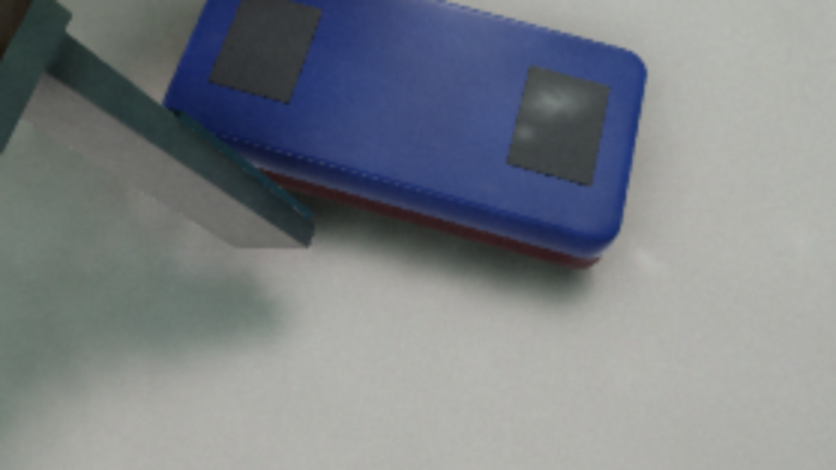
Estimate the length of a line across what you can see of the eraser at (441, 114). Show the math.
Real size ≈ 11.1 cm
Edges: (186, 43), (632, 168)
Size in the image = √((632 − 186)² + (168 − 43)²) = 463 px
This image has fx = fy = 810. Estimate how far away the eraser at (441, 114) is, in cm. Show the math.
Depth = focal length × real size / size in the image = 810 × 11.1 / 463 = 19.4 cm
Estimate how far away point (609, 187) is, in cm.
18.8
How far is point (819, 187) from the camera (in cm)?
21.7
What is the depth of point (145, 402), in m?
0.187
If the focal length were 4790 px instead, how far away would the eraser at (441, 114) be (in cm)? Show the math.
Depth = focal length × real size / size in the image = 4790 × 11.1 / 463 = 114.8 cm
